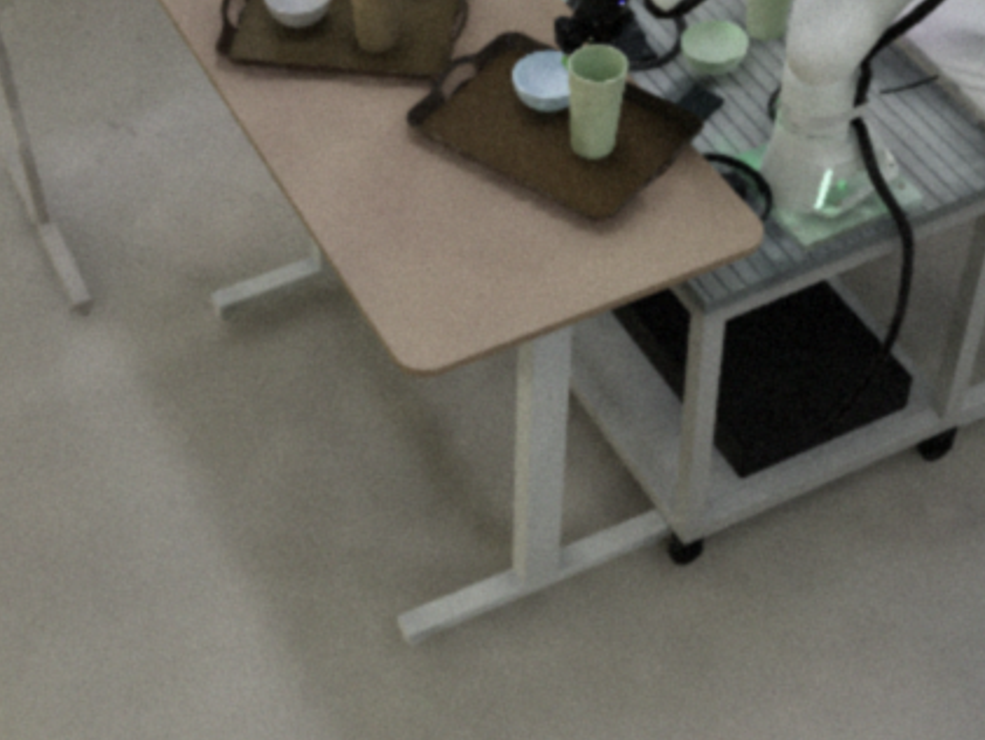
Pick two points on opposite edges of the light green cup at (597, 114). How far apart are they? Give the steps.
Real size: about 17.5 cm
Edges: (597, 44), (597, 159)
Size in the image = 159 - 44 = 115 px
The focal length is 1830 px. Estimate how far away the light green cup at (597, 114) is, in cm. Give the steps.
Distance from the camera = focal length * real size / size in the image = 1830 * 17.5 / 115 = 278.5 cm
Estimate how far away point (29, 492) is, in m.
3.629
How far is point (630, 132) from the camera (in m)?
2.848
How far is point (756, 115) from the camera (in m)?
3.080
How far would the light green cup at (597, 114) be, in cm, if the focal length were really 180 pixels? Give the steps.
Distance from the camera = focal length * real size / size in the image = 180 * 17.5 / 115 = 27.4 cm
